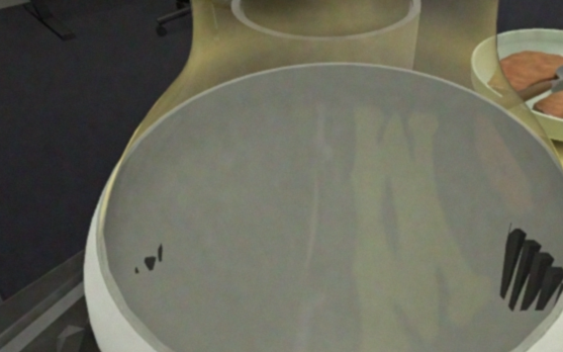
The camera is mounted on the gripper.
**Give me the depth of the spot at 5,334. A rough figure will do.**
0.04 m

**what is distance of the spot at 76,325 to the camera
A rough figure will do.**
0.05 m

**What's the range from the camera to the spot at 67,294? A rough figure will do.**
0.05 m

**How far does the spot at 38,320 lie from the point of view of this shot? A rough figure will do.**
0.04 m

